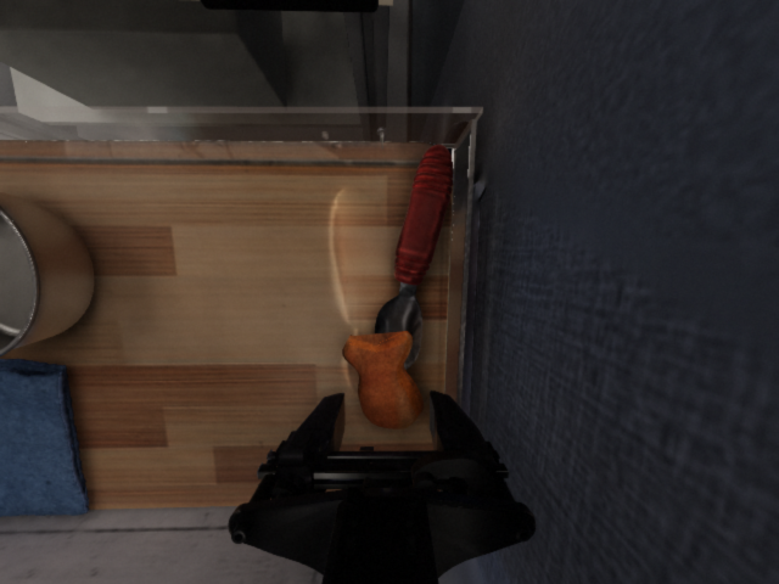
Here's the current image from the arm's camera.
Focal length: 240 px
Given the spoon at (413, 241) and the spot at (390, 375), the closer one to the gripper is the spot at (390, 375).
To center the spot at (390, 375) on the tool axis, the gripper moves 0.2 centimeters to the right and 1.7 centimeters up.
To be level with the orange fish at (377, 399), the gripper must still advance 0.7 centimeters.
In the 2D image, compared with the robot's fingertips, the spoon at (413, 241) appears higher.
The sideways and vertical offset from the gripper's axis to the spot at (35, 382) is 22.3 centimeters to the left and 1.0 centimeters up.
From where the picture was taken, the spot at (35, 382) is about 15.5 centimeters away.
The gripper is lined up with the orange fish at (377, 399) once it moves 0.6 centimeters to the left and 0.0 centimeters up.
